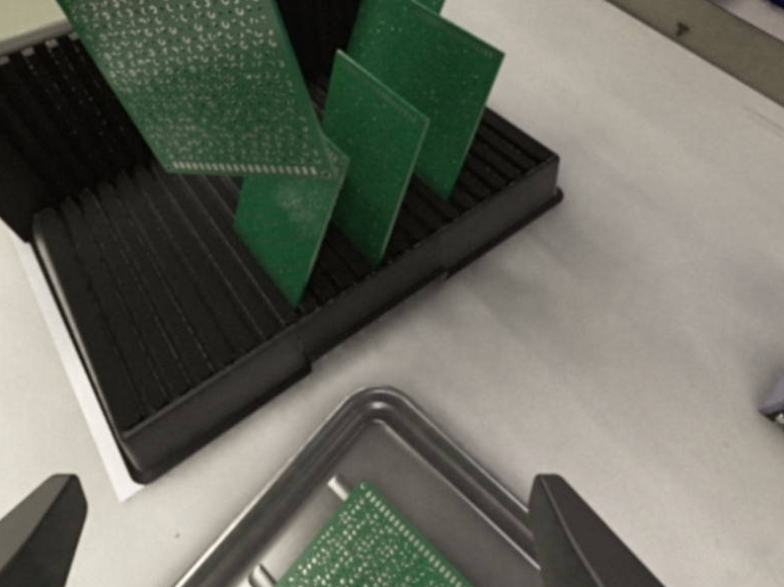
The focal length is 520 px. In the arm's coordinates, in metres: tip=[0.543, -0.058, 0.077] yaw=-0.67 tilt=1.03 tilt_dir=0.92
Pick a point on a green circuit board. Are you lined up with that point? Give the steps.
Green circuit board: at (368, 123)
Spot straight below the gripper: (336, 525)
Offset right in the picture ≈ 0.015 m
Offset up in the picture ≈ 0.144 m
Picture right, in the arm's axes = (cos(yaw), sin(yaw)) = (cos(-0.67), sin(-0.67)) = (0.784, -0.621)
Picture up, in the arm's axes = (-sin(yaw), cos(yaw)) = (0.621, 0.784)
Move = offset right × picture right + offset up × picture up = 0.015 × (0.784, -0.621) + 0.144 × (0.621, 0.784) = (0.101, 0.104) m
Goal = tip + move = (0.543, -0.058) + (0.101, 0.104) = (0.644, 0.046) m
Distance to move = √(0.101² + 0.104²) = 0.145 m
Lined up (within 0.02 m)? 0.145 ≥ 0.02, so no
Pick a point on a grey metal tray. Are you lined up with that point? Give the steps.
Grey metal tray: at (480, 510)
Spot straight below the gripper: (336, 525)
Offset right in the picture ≈ 0.059 m
Offset up in the picture ≈ 0.006 m
Picture right, in the arm's axes = (cos(yaw), sin(yaw)) = (cos(-0.67), sin(-0.67)) = (0.784, -0.621)
Picture up, in the arm's axes = (-sin(yaw), cos(yaw)) = (0.621, 0.784)
Move = offset right × picture right + offset up × picture up = 0.059 × (0.784, -0.621) + 0.006 × (0.621, 0.784) = (0.050, -0.032) m
Goal = tip + move = (0.543, -0.058) + (0.050, -0.032) = (0.593, -0.090) m
Distance to move = √(0.050² + (-0.032)²) = 0.059 m
Lined up (within 0.02 m)? 0.059 ≥ 0.02, so no
